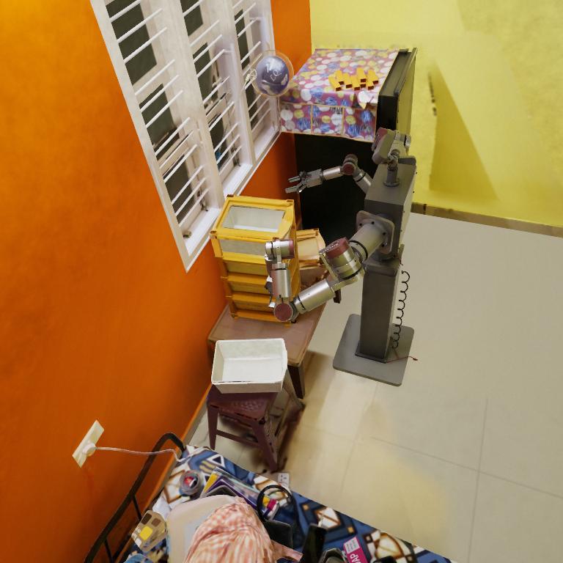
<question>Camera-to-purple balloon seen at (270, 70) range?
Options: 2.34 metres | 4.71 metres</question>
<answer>2.34 metres</answer>
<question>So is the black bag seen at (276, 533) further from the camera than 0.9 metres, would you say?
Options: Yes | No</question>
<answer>Yes</answer>
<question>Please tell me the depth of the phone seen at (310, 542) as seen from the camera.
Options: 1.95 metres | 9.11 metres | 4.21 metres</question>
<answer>1.95 metres</answer>
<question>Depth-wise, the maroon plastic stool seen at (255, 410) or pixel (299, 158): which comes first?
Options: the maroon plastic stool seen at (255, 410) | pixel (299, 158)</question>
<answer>the maroon plastic stool seen at (255, 410)</answer>
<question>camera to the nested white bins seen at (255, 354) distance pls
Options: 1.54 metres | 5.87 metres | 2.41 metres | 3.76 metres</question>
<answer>2.41 metres</answer>
